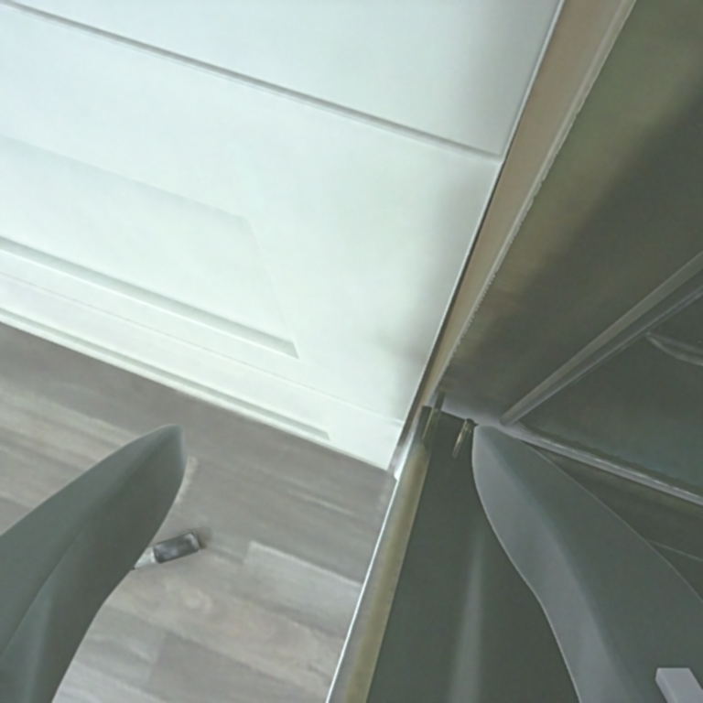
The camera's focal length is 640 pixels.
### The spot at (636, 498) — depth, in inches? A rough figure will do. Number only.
17

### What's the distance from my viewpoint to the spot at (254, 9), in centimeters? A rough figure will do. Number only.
11

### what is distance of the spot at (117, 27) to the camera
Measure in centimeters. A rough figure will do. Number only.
12

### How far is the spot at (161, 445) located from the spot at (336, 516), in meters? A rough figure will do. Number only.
0.64

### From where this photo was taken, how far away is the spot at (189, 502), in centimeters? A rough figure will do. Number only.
78

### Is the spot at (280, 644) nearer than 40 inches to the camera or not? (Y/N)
Y.

